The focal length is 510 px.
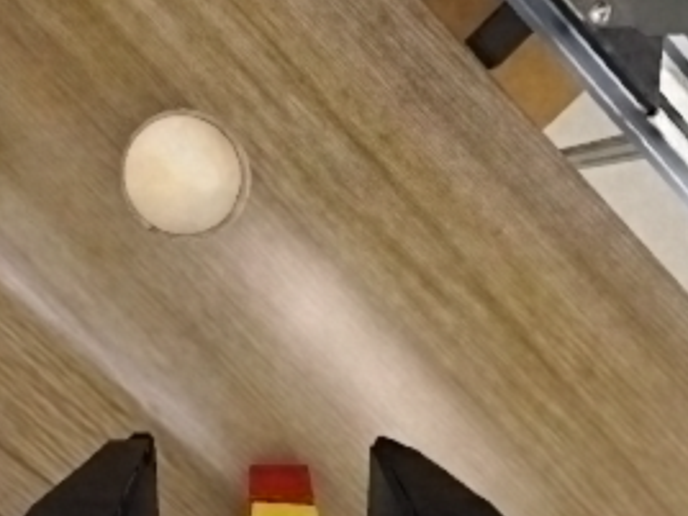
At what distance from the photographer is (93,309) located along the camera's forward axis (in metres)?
0.230

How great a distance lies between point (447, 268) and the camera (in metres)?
0.261

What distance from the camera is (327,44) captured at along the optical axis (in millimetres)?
243

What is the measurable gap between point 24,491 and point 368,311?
0.662 feet

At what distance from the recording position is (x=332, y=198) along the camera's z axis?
24.8 centimetres

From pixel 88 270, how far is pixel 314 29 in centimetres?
15.6

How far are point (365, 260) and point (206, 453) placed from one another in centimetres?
12.7

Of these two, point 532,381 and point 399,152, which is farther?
point 532,381

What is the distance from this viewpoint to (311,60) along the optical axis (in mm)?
242

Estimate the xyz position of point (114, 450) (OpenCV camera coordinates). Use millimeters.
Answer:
(-52, 43, 102)

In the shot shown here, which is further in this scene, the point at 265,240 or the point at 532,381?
the point at 532,381

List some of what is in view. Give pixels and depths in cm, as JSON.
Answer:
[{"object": "red block", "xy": [296, 478], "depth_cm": 23.8}]

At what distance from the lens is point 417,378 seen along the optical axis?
0.861ft

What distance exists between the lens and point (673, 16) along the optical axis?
0.850ft

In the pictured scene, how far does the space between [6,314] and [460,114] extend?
240 mm

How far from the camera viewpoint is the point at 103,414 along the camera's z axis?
0.768 feet

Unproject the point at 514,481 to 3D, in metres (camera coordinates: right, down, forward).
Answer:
(0.083, 0.118, 0.276)
